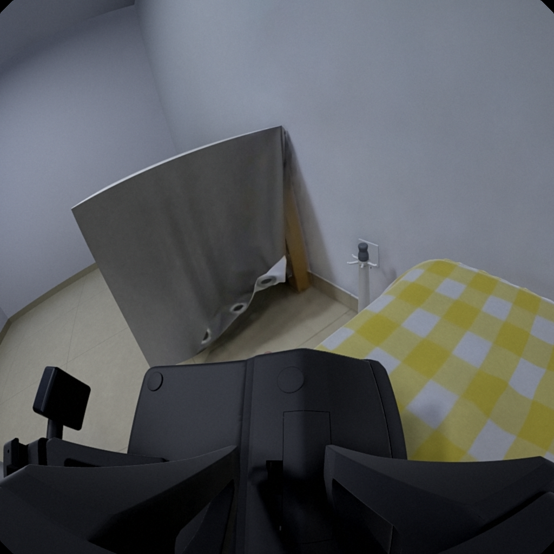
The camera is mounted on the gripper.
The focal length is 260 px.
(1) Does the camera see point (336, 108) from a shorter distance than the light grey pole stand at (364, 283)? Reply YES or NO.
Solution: YES
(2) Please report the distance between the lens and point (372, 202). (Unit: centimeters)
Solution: roughly 74.1cm
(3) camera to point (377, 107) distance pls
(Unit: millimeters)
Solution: roughly 544mm
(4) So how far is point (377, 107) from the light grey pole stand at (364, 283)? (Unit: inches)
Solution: roughly 20.4in
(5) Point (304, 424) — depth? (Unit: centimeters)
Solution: roughly 9.1cm
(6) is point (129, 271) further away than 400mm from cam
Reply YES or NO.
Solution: YES
